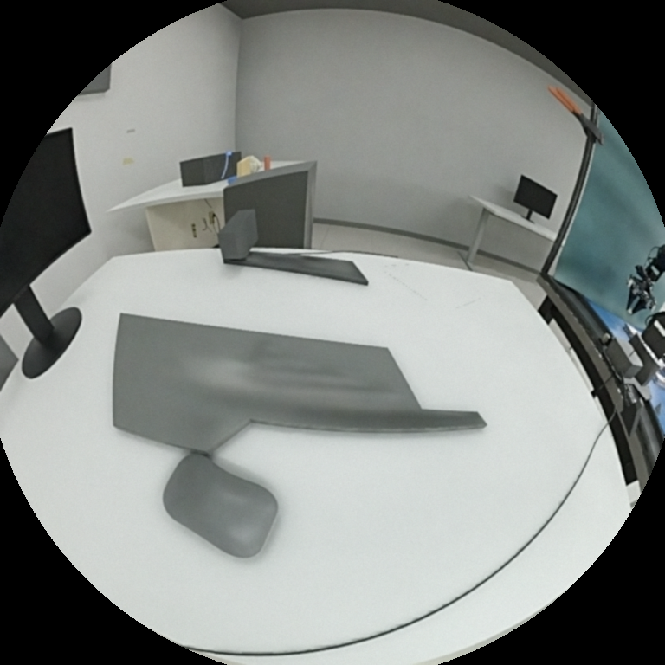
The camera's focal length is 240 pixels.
**Determine the distance from the grey angular plate located at (357, 382) to the mouse located at (205, 504). Roughly is fine.**
19 centimeters

**Please determine how far apart the point at (397, 519) and the dark grey bracket located at (244, 228) are. Roughly is fine.**
48 centimeters

**Looking at this photo, what's the depth of the point at (384, 538)? Roughly is fine.**
15 centimeters

**Tell me the distance between the camera and the point at (252, 475). Roughly is fine.**
18 centimeters

**Find the depth of the grey angular plate located at (357, 382). Roughly is fine.**
26 centimeters

**How much distance separates the camera from the point at (309, 467)? Roughly is fine.**
20 centimeters

**Camera-to-dark grey bracket located at (244, 228) range? Roughly is fine.**
40 centimeters

**From this vantage point, how far off is the mouse located at (205, 504)? Roughly is fine.**
13 centimeters

